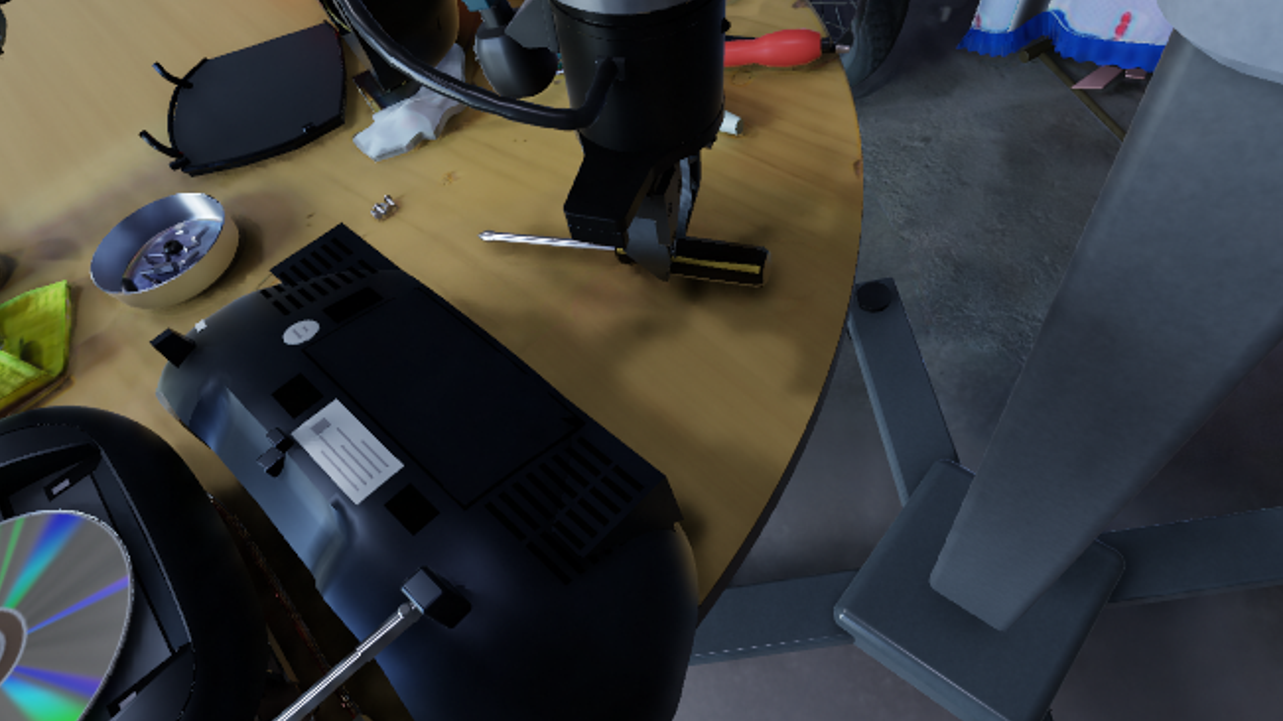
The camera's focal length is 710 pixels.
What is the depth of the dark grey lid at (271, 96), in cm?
55.6
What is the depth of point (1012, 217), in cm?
135.4
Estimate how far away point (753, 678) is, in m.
0.997
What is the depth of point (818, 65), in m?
0.478
